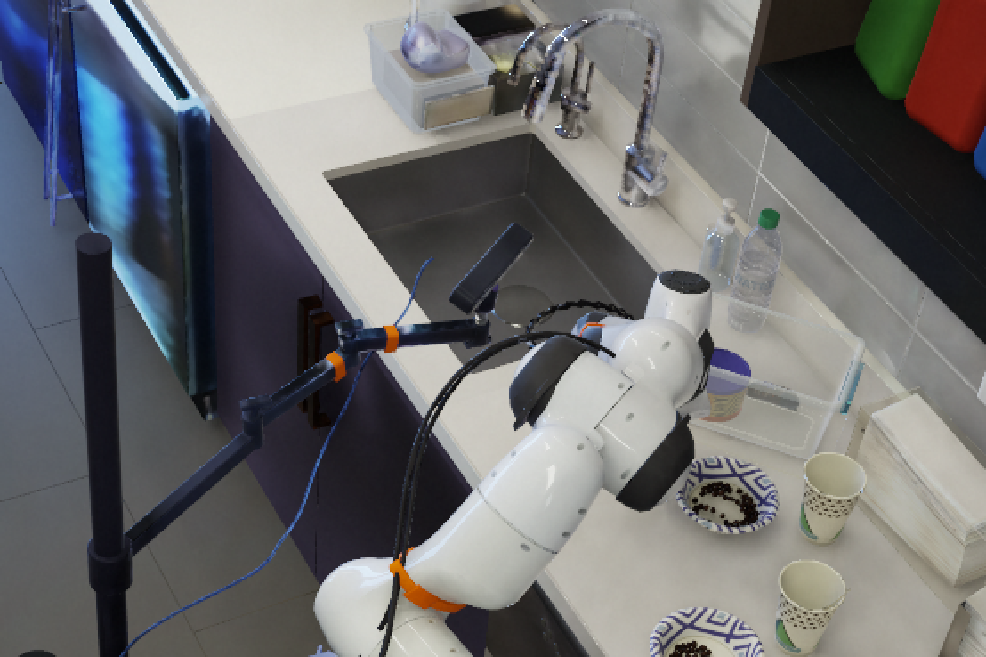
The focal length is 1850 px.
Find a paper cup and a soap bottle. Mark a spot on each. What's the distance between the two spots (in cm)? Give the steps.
Paper cup: at (842, 474), depth ~ 258.8 cm
Soap bottle: at (723, 235), depth ~ 291.4 cm
Difference across the image ~ 39.3 cm
Depth difference = 291.4 - 258.8 = 32.6 cm
Total distance = sqrt(difference across the image**2 + depth difference**2) = sqrt(39.3**2 + 32.6**2) = 51.1 cm
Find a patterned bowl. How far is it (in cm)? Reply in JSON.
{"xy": [744, 476], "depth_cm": 265.1}
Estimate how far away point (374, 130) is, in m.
3.193
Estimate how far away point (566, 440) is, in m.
1.897
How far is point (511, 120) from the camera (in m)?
3.263
